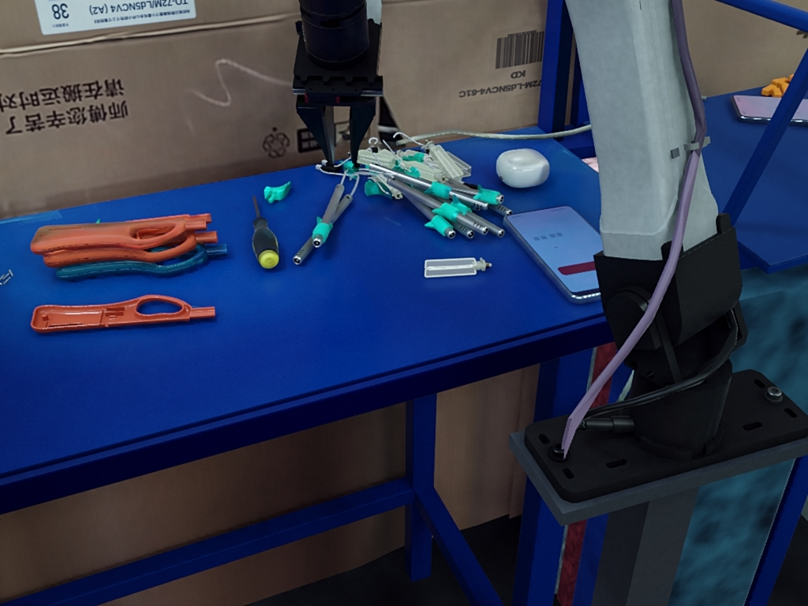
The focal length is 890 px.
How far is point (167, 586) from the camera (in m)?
1.319
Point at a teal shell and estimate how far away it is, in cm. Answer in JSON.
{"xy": [141, 271], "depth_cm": 82.0}
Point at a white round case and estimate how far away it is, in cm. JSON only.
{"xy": [521, 170], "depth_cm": 94.7}
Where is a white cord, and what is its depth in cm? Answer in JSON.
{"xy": [437, 133], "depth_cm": 106.8}
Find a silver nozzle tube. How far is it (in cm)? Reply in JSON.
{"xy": [324, 230], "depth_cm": 84.6}
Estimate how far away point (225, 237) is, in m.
0.881
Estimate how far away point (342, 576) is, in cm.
145.6
